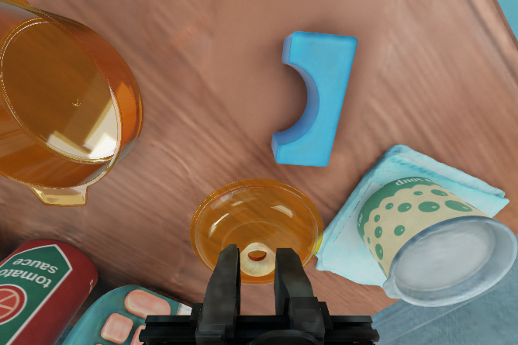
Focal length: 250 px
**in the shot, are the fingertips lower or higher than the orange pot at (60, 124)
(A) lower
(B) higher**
(A)

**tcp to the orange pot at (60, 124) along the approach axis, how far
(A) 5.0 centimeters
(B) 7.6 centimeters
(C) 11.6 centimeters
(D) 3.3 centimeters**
(A)

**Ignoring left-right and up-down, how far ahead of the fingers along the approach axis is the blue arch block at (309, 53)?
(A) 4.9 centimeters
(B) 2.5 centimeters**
(B)

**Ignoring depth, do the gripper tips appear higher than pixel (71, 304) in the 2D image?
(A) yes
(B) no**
(A)

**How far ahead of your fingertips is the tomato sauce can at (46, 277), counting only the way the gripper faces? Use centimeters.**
1.6 centimeters.

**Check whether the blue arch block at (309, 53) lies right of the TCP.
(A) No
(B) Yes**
(B)

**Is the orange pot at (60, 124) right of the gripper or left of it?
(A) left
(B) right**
(A)

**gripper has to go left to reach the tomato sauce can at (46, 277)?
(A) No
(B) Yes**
(B)

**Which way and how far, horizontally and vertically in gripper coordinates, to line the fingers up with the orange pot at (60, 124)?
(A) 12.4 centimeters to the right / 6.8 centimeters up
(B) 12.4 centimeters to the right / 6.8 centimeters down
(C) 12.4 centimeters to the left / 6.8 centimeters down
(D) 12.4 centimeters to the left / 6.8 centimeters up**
(D)

